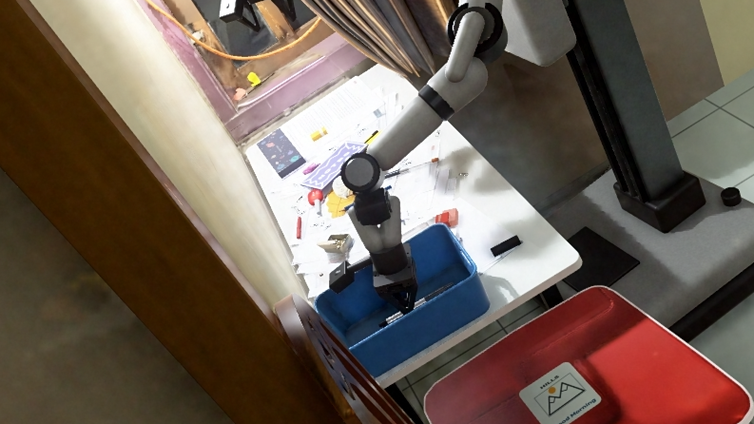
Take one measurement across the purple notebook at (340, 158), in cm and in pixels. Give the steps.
True size ≈ 15.7 cm
Endpoints: (310, 188), (357, 142)
Size in the image = √((357 − 310)² + (188 − 142)²) = 66 px
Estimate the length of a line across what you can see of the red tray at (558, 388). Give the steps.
True size ≈ 48.9 cm
Endpoints: (430, 388), (745, 388)
Size in the image = 745 − 430 = 315 px
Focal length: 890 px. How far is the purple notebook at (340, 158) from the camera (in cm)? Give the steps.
Distance from the camera = focal length × true size / size in the image = 890 × 15.7 / 66 = 211.7 cm
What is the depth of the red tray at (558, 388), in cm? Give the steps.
Distance from the camera = focal length × true size / size in the image = 890 × 48.9 / 315 = 138.2 cm
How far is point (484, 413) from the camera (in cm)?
144.4
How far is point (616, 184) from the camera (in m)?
2.140
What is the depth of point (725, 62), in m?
2.558
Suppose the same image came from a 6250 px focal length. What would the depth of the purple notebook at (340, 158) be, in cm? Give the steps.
Distance from the camera = focal length × true size / size in the image = 6250 × 15.7 / 66 = 1486.7 cm
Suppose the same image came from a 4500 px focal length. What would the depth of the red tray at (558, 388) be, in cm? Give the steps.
Distance from the camera = focal length × true size / size in the image = 4500 × 48.9 / 315 = 698.6 cm
